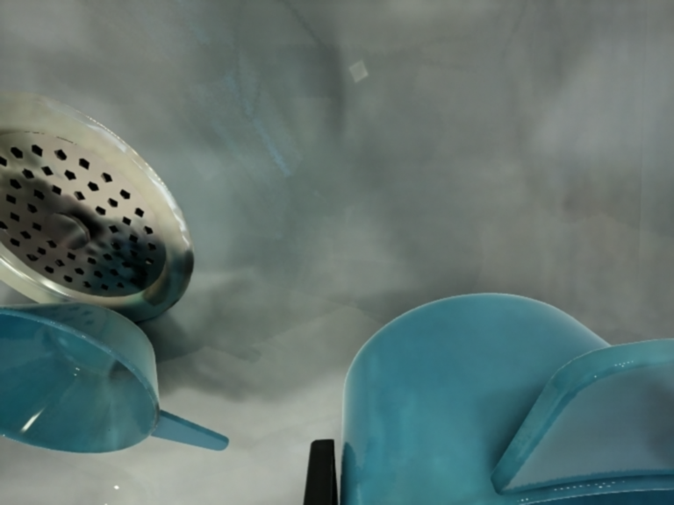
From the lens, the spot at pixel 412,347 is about 67 mm away.
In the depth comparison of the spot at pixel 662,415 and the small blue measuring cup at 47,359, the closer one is the spot at pixel 662,415.
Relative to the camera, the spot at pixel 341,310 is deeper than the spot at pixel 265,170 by 33 mm.
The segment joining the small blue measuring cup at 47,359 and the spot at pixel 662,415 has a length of 234 mm.
